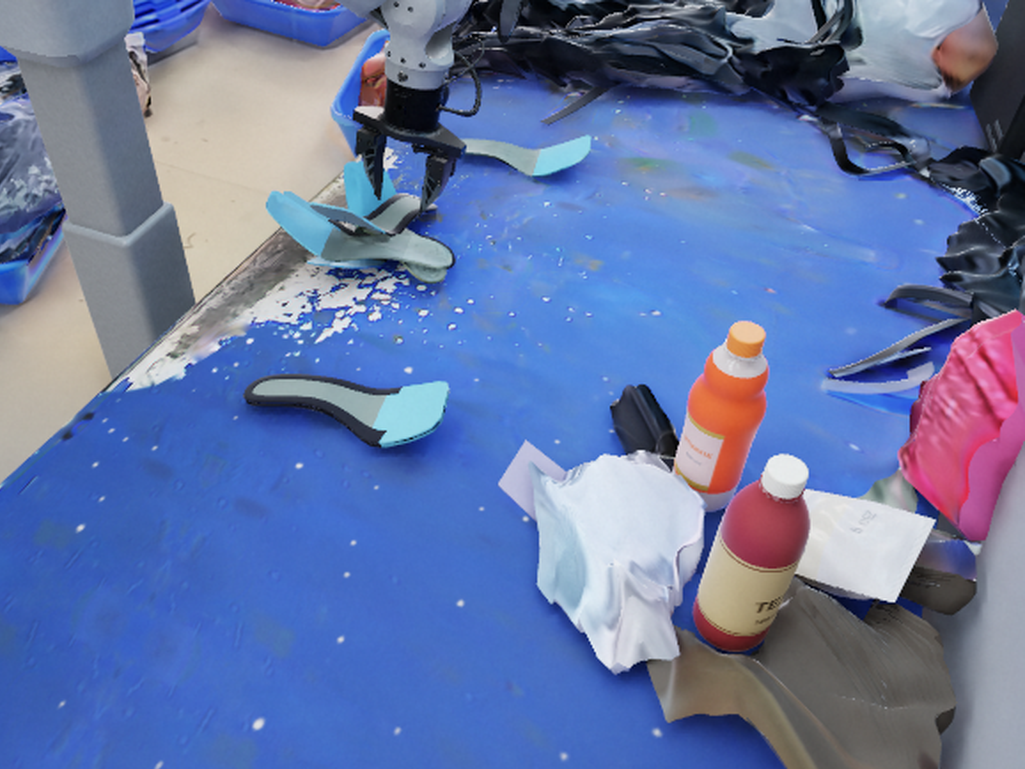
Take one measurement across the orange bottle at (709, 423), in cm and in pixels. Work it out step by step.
Physical size ≈ 6.2 cm
Endpoints: (686, 415), (753, 438)
Size in the image = sqrt((753 - 686)^2 + (438 - 415)^2) = 71 px
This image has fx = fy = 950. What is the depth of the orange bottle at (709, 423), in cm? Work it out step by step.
Distance from the camera = focal length * physical size / size in the image = 950 * 6.2 / 71 = 83.0 cm
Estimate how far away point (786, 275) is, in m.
1.211
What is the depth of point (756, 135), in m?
1.461
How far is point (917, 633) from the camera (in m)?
0.789
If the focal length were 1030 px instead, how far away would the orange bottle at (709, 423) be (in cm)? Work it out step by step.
Distance from the camera = focal length * physical size / size in the image = 1030 * 6.2 / 71 = 89.9 cm
